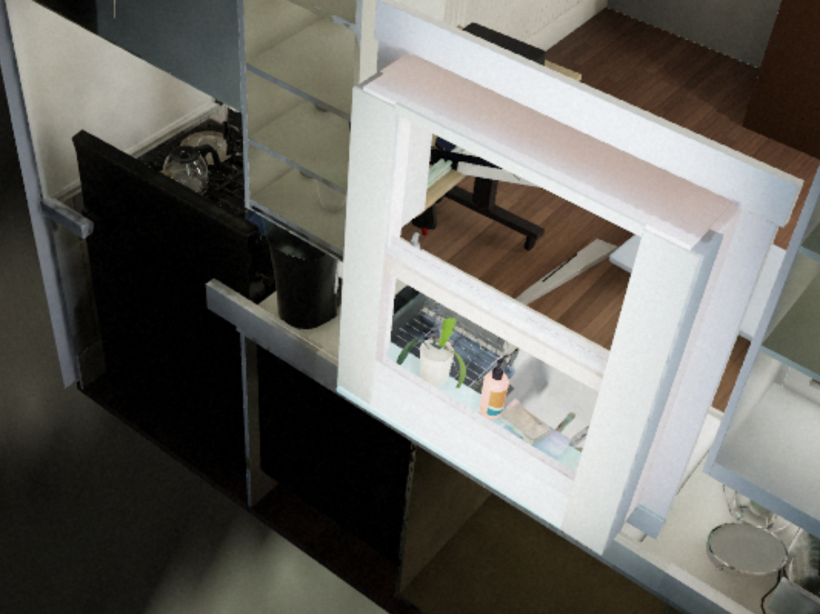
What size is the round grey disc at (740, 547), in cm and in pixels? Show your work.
Actual size ~ 19.0 cm
Endpoints: (710, 531), (779, 569)
Apparent size = sqrt((779 - 710)**2 + (569 - 531)**2) = 79 px
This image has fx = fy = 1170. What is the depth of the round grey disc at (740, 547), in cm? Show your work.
Depth = focal length * actual size / apparent size = 1170 * 19.0 / 79 = 281.4 cm
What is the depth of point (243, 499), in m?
4.167
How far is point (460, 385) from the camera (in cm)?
297.3
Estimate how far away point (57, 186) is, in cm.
389.4
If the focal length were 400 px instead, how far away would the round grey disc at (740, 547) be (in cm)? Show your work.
Depth = focal length * actual size / apparent size = 400 * 19.0 / 79 = 96.2 cm
